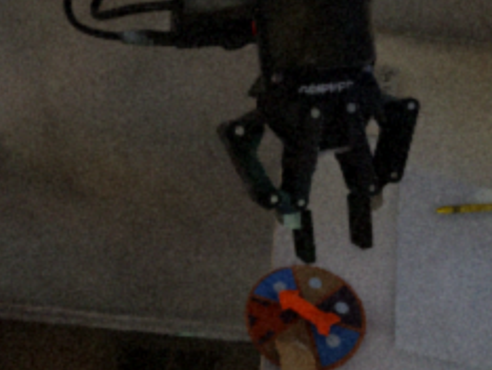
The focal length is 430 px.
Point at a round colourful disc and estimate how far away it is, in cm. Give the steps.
Position in the image: (333, 318)
Opposite edges: (246, 308), (365, 328)
Size in the image = sqrt((365 - 246)**2 + (328 - 308)**2) = 121 px
Real size ~ 9.6 cm
Distance from the camera = focal length * real size / size in the image = 430 * 9.6 / 121 = 34.1 cm
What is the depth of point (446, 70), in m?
0.661
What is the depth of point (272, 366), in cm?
31.4
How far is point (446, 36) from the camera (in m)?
0.734
